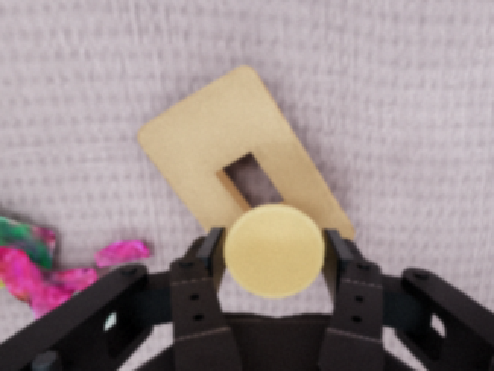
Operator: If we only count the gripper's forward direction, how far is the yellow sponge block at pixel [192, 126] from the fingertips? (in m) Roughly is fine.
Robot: 0.02 m
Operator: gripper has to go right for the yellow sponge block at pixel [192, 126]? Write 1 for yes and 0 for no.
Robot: 0
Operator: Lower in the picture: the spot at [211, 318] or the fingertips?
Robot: the spot at [211, 318]
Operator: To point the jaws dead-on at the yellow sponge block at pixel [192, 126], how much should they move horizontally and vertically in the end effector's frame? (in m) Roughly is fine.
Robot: left by 0.04 m; up by 0.06 m
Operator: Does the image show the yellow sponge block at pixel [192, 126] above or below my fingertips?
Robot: above
